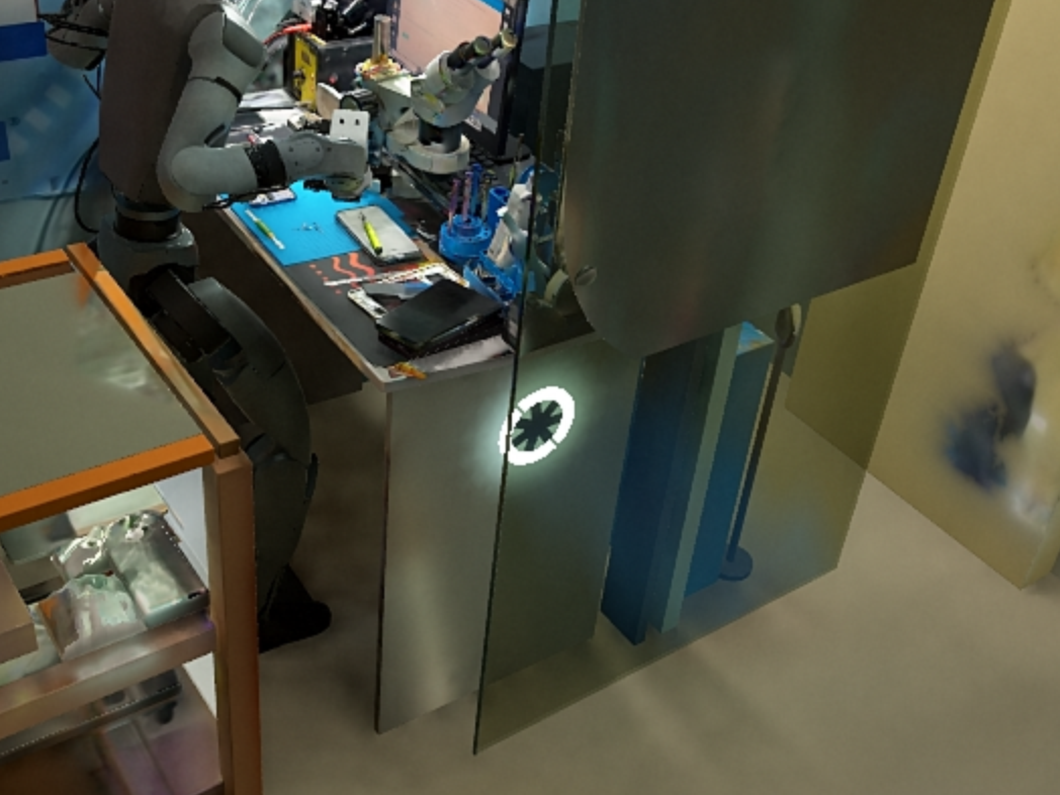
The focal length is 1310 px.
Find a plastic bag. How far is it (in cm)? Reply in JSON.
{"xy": [65, 557], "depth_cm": 148.3}
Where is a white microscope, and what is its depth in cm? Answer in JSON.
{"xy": [421, 100], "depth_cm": 192.1}
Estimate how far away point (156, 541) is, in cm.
150.9
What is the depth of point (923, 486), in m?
2.688
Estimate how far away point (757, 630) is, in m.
2.386
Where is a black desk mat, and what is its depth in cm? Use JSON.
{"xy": [352, 330], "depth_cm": 175.9}
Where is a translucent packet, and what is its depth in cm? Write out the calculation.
Position in the image: (172, 593)
Edges: (127, 594), (188, 559)
Size in the image = sqrt((188 - 127)^2 + (594 - 559)^2) = 70 px
Physical size: about 7.6 cm
Distance = focal length * physical size / size in the image = 1310 * 7.6 / 70 = 142.2 cm
